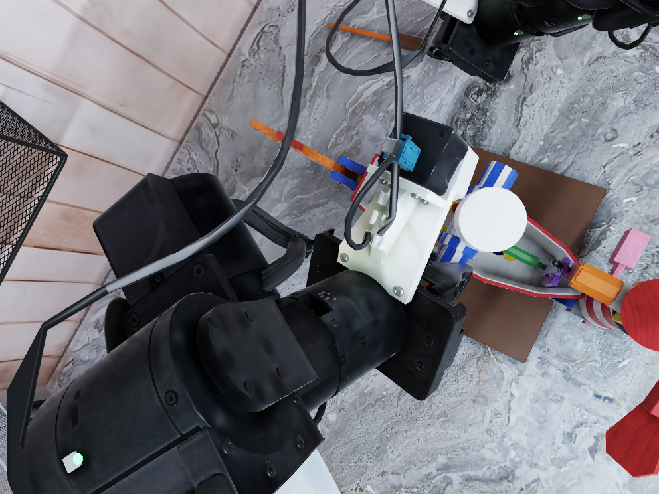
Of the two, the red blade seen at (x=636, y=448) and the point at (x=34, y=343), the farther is the red blade seen at (x=636, y=448).
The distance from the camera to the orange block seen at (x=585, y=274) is 0.288 m.
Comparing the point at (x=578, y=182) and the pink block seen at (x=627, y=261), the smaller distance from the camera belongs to the pink block seen at (x=627, y=261).
